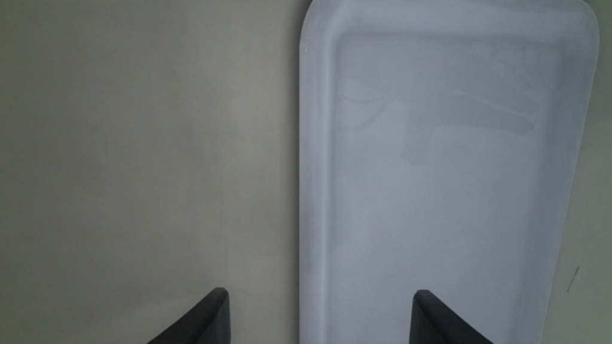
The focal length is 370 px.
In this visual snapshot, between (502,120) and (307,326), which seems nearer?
(307,326)

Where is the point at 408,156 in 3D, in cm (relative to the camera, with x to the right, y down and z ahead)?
(4.8, -0.7, 17.6)

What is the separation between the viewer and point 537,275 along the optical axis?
250mm

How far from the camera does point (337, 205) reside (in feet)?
0.535

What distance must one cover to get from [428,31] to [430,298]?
11.3 centimetres

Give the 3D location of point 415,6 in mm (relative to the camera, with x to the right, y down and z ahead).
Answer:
(43, -66, 149)

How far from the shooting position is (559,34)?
0.676 ft

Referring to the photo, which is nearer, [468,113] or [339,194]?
[339,194]

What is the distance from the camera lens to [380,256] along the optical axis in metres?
0.183

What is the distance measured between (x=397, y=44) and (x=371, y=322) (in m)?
0.136

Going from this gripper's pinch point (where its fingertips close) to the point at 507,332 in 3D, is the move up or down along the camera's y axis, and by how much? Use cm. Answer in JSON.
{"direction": "down", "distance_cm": 6.5}

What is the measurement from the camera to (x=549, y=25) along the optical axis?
19.5 centimetres

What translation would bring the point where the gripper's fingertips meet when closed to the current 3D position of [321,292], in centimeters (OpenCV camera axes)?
(0.2, 0.5, 3.7)

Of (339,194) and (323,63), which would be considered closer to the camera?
(323,63)

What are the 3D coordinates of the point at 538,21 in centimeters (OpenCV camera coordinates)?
(11.6, -7.6, 18.8)

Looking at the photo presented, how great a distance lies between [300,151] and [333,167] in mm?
24

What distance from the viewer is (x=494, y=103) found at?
19.7 centimetres

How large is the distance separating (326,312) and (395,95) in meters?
0.103

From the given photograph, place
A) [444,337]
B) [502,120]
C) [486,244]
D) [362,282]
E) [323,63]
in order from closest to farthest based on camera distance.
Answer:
[444,337] < [323,63] < [362,282] < [502,120] < [486,244]

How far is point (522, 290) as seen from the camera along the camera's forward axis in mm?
255

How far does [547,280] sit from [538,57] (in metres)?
0.146

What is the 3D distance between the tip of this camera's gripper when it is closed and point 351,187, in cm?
6.0

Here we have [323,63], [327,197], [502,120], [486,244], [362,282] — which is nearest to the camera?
[323,63]

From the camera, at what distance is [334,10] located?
130 mm

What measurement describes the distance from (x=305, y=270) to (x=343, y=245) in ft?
0.089

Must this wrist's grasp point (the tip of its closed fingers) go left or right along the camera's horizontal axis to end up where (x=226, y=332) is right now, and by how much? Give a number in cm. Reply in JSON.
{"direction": "left", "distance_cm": 3.0}

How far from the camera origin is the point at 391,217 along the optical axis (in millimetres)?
181
